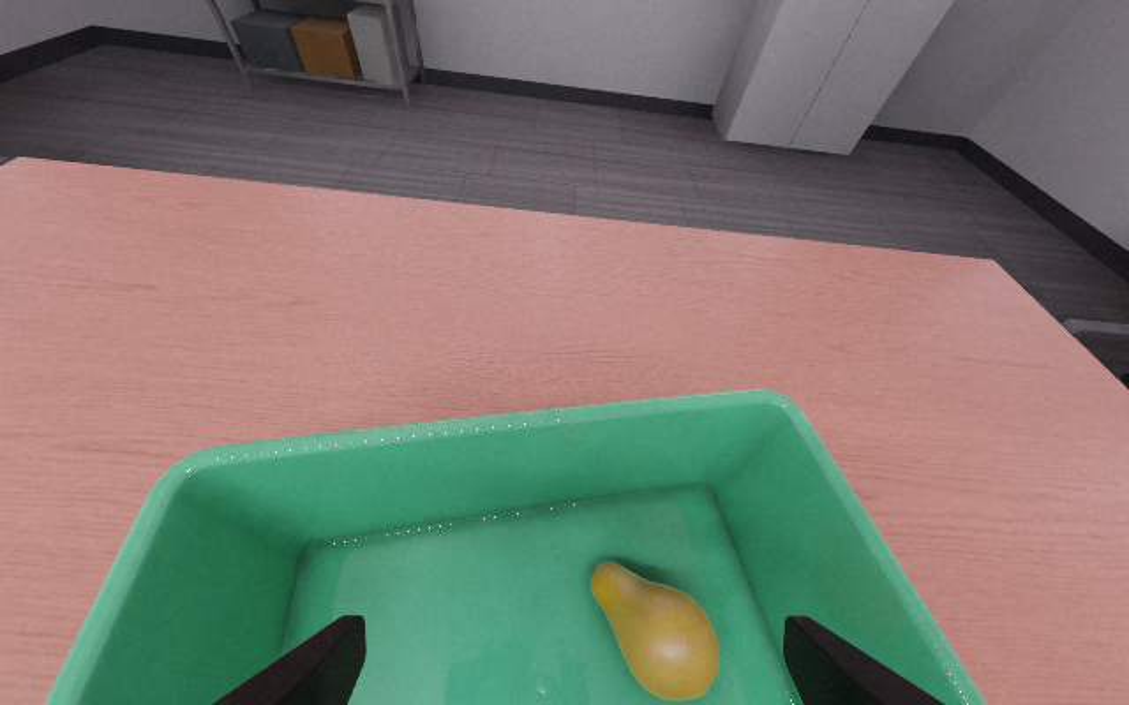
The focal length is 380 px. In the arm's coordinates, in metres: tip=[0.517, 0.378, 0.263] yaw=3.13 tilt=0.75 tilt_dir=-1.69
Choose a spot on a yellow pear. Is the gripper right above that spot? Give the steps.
Yellow pear: at (657, 647)
Spot straight below the gripper: (532, 641)
Error right in the picture ~ 0.075 m
Error up in the picture ~ -0.004 m
Picture right, in the arm's axes = (cos(yaw), sin(yaw)) = (cos(3.13), sin(3.13)) = (-1.000, 0.012)
Picture up, in the arm's axes = (-sin(yaw), cos(yaw)) = (-0.012, -1.000)
Move = error right * picture right + error up * picture up = 0.075 * (-1.000, 0.012) + (-0.004) * (-0.012, -1.000) = (-0.075, 0.005) m
New position = tip + move = (0.517, 0.378) + (-0.075, 0.005) = (0.442, 0.383) m
Distance to move = sqrt((-0.075)**2 + 0.005**2) = 0.075 m
Lined up (within 0.02 m)? 0.075 >= 0.02, so no
